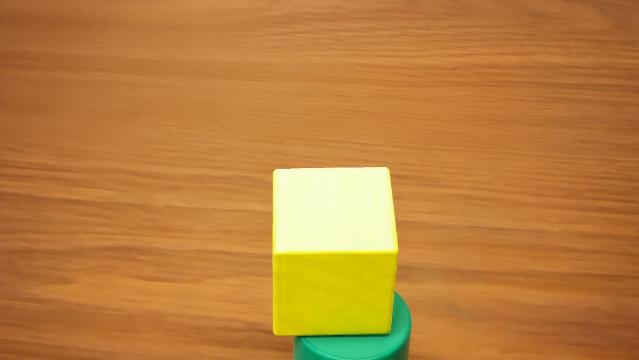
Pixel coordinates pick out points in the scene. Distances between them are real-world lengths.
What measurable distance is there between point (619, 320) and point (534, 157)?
3.19 inches

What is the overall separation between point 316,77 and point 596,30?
0.118 meters

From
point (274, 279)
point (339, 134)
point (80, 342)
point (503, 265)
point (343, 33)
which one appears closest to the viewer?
point (274, 279)

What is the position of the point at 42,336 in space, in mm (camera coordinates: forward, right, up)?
(397, -85, -48)

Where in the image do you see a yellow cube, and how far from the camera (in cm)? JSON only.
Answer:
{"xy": [318, 280], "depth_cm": 30.3}

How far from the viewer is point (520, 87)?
0.496 metres

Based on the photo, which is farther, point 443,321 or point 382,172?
point 443,321

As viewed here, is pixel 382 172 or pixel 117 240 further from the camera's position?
pixel 117 240

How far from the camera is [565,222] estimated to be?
439 millimetres

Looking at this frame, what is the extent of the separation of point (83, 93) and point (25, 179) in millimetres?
51

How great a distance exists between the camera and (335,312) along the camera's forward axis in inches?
12.22

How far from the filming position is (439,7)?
537 millimetres

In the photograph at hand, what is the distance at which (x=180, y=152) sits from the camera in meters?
0.464

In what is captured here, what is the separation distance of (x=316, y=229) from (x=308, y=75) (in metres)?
0.204

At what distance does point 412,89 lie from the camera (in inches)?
19.48

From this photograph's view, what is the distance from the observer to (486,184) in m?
0.454

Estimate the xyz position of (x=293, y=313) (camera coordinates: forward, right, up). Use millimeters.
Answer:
(310, -6, -32)

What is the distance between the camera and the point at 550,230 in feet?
1.431
